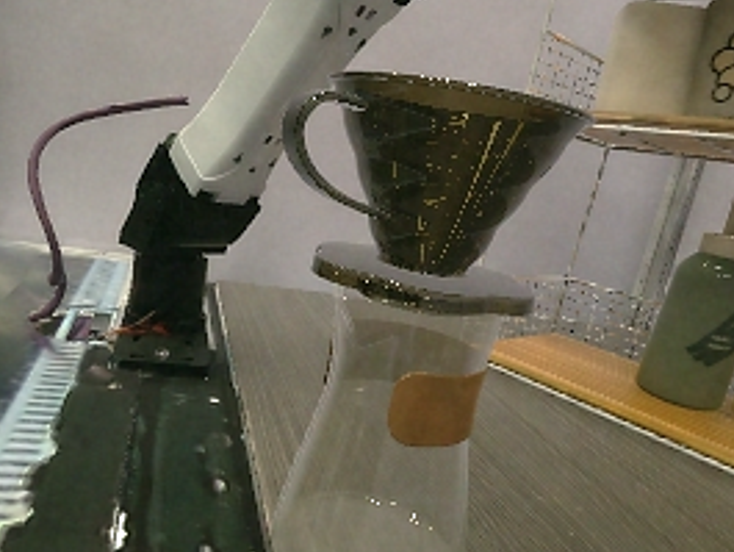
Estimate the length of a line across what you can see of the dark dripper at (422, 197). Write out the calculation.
True size ~ 7.6 cm
Opposite edges: (401, 304), (446, 80)
Size in pixels = sqrt((446 - 401)**2 + (304 - 80)**2) = 228 px
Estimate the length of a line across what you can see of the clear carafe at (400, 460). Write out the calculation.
True size ~ 7.2 cm
Opposite edges: (302, 441), (467, 473)
Size in pixels = sqrt((467 - 302)**2 + (473 - 441)**2) = 168 px
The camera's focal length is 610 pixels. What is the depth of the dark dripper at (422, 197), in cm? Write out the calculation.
Distance from the camera = focal length * true size / size in pixels = 610 * 7.6 / 228 = 20.3 cm
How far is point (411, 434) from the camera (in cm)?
23.8
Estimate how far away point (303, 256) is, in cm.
87.1
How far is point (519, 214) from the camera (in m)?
0.933
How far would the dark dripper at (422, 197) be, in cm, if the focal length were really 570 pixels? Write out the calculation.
Distance from the camera = focal length * true size / size in pixels = 570 * 7.6 / 228 = 19.0 cm
